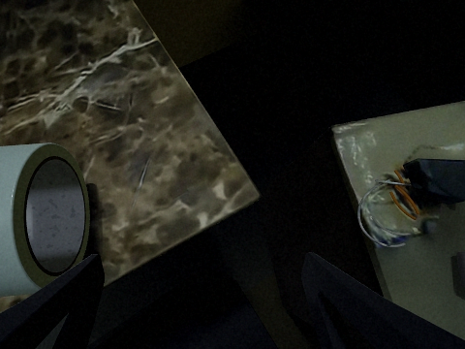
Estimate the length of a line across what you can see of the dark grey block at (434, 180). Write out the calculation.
Real span ~ 6.2 cm
Opposite edges: (434, 198), (436, 159)
Span in pixels = sqrt((436 - 434)**2 + (198 - 159)**2) = 39 px
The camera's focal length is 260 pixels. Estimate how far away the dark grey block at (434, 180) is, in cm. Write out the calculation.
Distance = focal length * real span / span in pixels = 260 * 6.2 / 39 = 41.3 cm
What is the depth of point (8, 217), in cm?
13.0
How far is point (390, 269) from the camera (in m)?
0.38
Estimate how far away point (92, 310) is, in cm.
9.7
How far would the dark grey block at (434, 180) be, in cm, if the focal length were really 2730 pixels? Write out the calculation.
Distance = focal length * real span / span in pixels = 2730 * 6.2 / 39 = 434.0 cm
